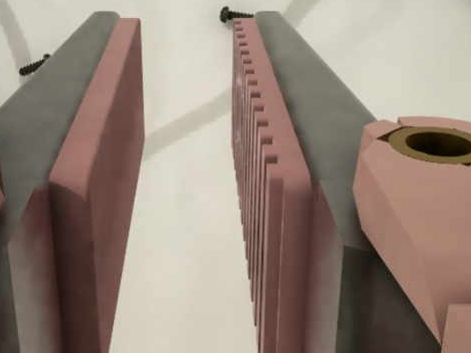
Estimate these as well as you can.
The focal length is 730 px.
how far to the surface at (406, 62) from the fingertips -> 88 mm.
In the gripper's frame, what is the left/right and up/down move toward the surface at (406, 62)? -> 52 mm to the right and 16 mm down.
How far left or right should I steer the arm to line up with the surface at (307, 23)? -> 29 mm to the right.
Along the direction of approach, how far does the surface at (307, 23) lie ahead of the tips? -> 73 mm.
